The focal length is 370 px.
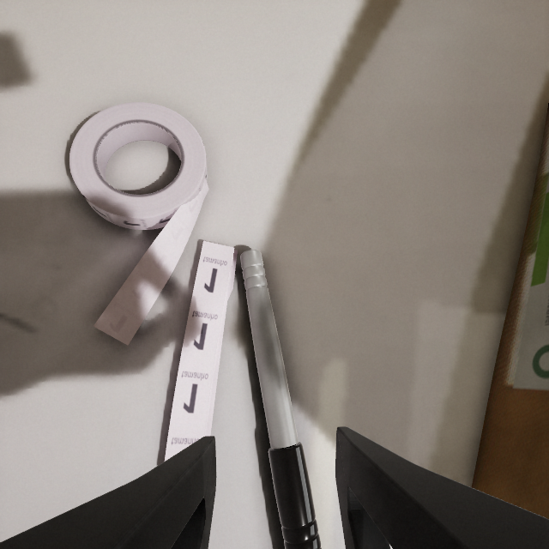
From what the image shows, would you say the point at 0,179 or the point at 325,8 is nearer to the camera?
the point at 0,179

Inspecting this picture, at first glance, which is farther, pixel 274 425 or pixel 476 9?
pixel 476 9

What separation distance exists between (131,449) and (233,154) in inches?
5.87

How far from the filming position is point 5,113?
7.32 inches

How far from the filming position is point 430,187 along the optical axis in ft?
0.693

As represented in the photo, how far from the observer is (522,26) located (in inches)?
10.18

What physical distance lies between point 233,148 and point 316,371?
0.124 m

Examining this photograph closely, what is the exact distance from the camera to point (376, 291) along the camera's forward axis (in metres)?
0.190

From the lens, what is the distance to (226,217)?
0.188 m

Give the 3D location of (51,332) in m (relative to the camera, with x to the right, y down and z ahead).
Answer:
(-0.097, 0.025, 0.162)

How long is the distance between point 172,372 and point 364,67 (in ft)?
0.684

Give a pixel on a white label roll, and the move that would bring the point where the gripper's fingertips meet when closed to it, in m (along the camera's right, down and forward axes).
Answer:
(142, 291), offset (-0.056, -0.039, 0.062)

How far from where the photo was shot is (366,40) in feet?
0.767

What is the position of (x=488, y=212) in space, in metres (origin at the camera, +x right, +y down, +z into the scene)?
(0.123, -0.036, 0.213)

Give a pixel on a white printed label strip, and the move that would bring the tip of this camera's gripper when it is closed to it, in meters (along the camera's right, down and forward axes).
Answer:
(189, 385), offset (-0.037, 0.001, 0.064)

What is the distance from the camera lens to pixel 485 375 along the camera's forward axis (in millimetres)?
186

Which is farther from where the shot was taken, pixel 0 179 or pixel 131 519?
pixel 0 179

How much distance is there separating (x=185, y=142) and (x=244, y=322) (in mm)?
91

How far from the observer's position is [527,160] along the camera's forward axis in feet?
0.745
